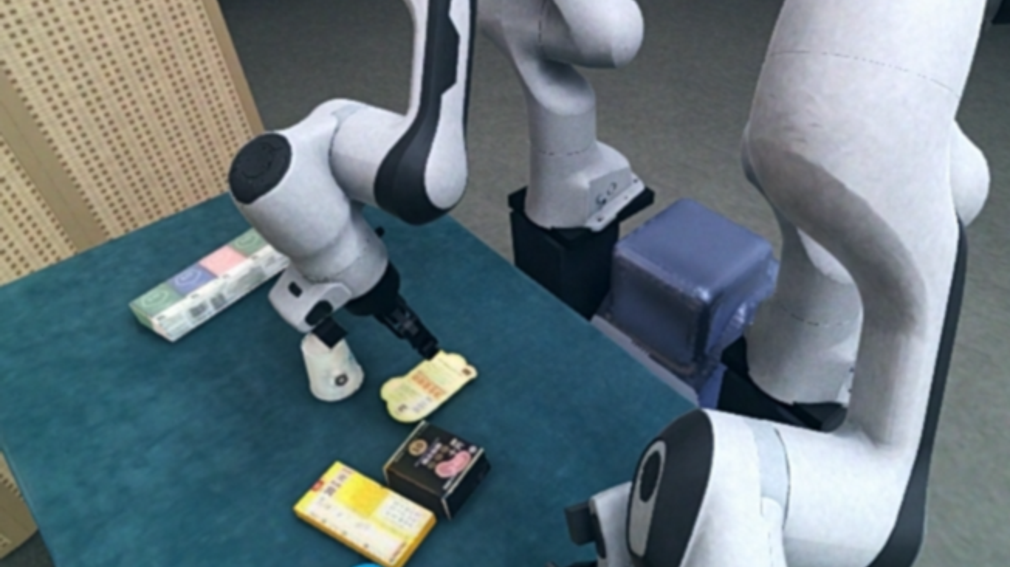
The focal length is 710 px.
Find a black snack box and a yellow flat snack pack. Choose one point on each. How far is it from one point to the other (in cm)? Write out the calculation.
Black snack box: at (453, 468), depth: about 85.3 cm
Yellow flat snack pack: at (405, 405), depth: about 95.9 cm
Gap in the image plane: about 10.4 cm
Depth gap = 95.9 - 85.3 = 10.6 cm
Total distance = sqrt(gap in the image plane^2 + depth gap^2) = sqrt(10.4^2 + 10.6^2) = 14.8 cm
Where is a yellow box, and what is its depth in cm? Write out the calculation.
Position in the image: (332, 507)
Edges: (347, 545), (381, 486)
Size in pixels = sqrt((381 - 347)^2 + (545 - 486)^2) = 68 px
True size: about 7.6 cm
Depth = focal length * true size / size in pixels = 710 * 7.6 / 68 = 79.4 cm
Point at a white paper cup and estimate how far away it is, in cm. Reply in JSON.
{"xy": [340, 375], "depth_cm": 96.4}
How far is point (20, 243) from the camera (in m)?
1.472
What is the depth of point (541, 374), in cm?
101.7
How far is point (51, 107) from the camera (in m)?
1.459
